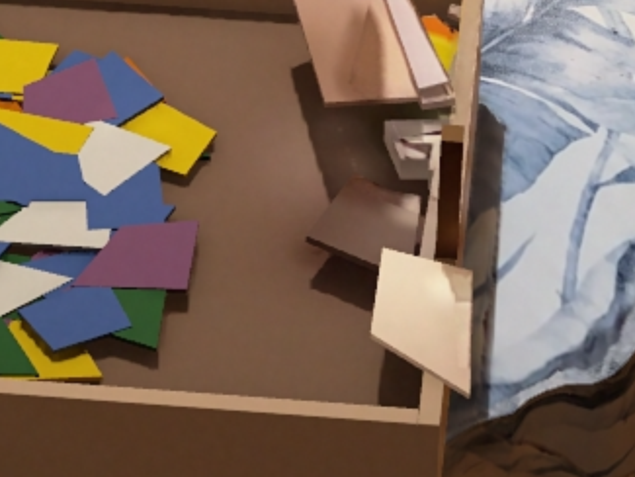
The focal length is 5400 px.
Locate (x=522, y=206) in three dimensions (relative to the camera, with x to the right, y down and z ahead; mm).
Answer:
(98, -15, 2587)

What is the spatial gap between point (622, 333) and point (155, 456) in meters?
0.284

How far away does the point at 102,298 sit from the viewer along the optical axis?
2.428 metres

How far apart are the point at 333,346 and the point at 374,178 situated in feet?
0.385

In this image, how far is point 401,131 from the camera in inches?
98.18

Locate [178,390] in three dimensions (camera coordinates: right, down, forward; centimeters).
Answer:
(-6.2, 6.7, 239.8)

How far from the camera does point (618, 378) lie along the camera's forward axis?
2.537 metres

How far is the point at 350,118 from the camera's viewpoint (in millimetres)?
2541

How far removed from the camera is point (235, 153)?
252.0 cm

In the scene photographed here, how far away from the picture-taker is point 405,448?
2353 mm

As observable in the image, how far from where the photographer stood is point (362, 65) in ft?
8.185

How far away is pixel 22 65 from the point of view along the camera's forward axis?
2.550 meters

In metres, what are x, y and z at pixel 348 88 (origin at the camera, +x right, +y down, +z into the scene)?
(0.014, -0.069, 2.482)

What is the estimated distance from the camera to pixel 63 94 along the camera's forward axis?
2.535 meters
